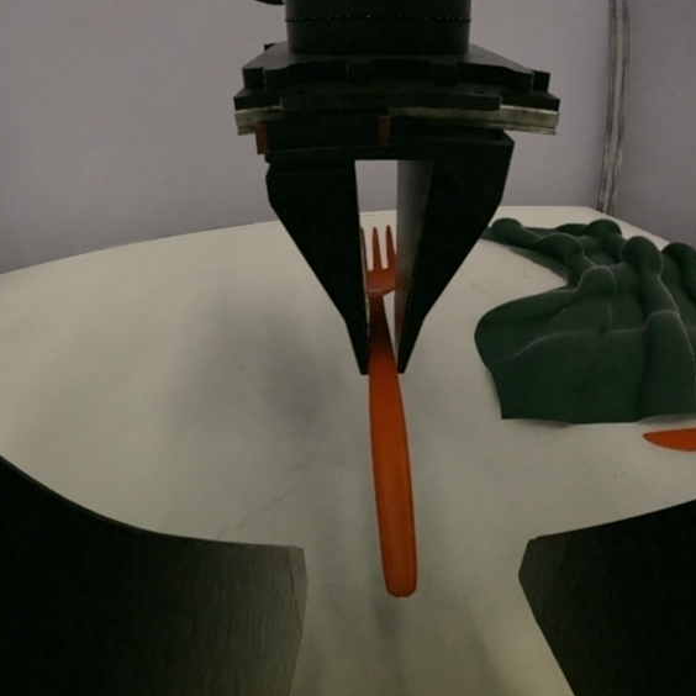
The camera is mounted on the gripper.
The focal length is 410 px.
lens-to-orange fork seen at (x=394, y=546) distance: 9.7 cm
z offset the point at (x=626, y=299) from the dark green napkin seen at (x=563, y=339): 7.0 cm
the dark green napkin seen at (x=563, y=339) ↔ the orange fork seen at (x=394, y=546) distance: 19.2 cm
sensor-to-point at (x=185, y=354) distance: 25.9 cm
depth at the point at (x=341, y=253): 10.7 cm
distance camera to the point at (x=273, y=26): 42.4 cm
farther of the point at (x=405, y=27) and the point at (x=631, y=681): the point at (x=405, y=27)
